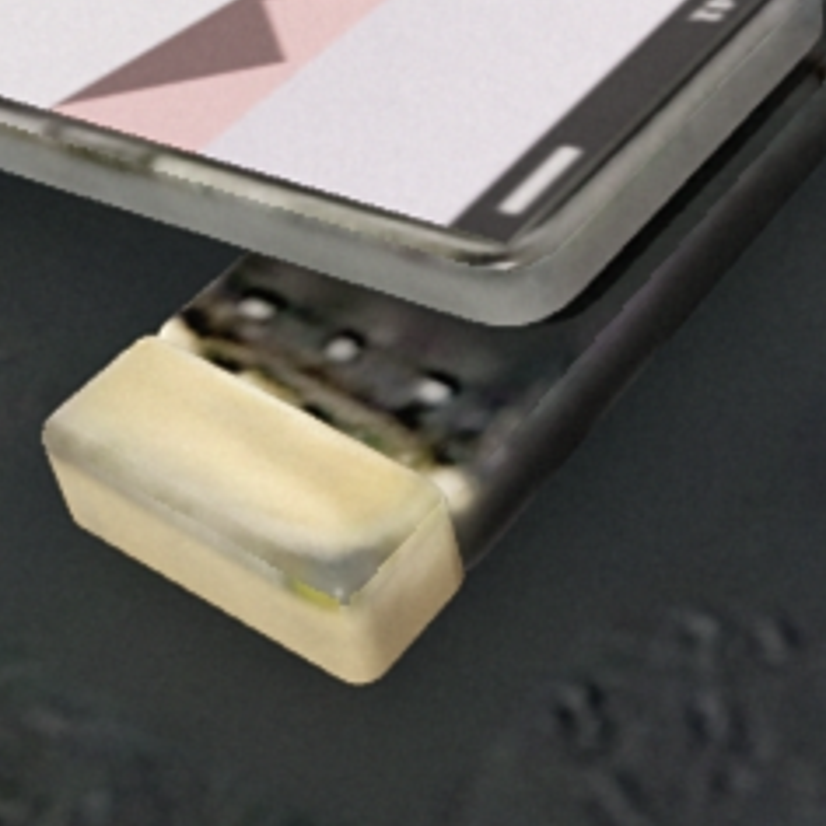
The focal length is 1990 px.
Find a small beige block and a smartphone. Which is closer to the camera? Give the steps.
Small beige block: at (330, 537), depth: about 21.4 cm
Smartphone: at (530, 120), depth: about 24.3 cm
Compare the depths: 21.4 < 24.3
Closer to the camera: small beige block
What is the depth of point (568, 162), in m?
0.23
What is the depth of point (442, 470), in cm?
22.1
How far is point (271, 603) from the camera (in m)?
0.22
